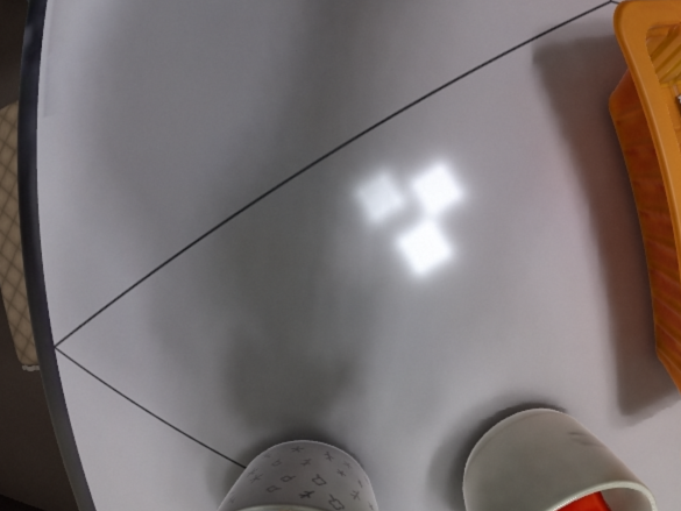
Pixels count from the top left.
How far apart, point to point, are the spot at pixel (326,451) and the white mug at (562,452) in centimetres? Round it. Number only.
11
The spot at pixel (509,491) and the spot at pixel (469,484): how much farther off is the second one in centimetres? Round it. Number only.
3
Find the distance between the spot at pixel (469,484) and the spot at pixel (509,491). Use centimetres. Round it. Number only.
4
